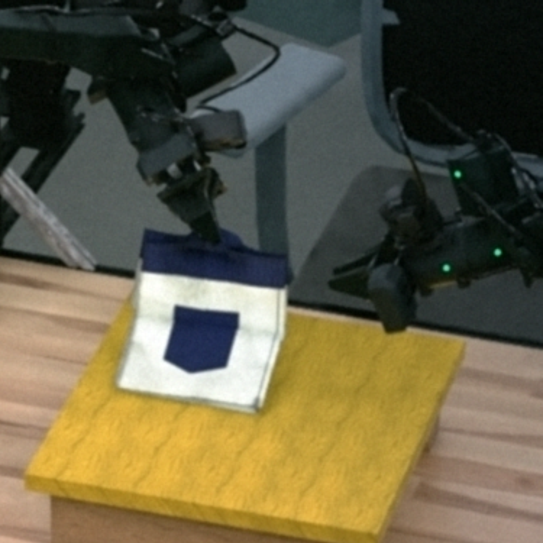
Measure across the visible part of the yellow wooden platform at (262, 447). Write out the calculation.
True span ~ 36.3 cm
Edges: (60, 412), (411, 473)
Span in pixels = sqrt((411 - 60)**2 + (473 - 412)**2) = 356 px
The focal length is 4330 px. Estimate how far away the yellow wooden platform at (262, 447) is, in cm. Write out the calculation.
Depth = focal length * true span / span in pixels = 4330 * 36.3 / 356 = 441.5 cm
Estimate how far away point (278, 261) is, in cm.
438.9
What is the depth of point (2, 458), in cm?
450.4
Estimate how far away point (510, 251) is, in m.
4.25
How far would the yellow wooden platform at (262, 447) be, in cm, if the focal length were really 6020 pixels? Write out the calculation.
Depth = focal length * true span / span in pixels = 6020 * 36.3 / 356 = 613.8 cm
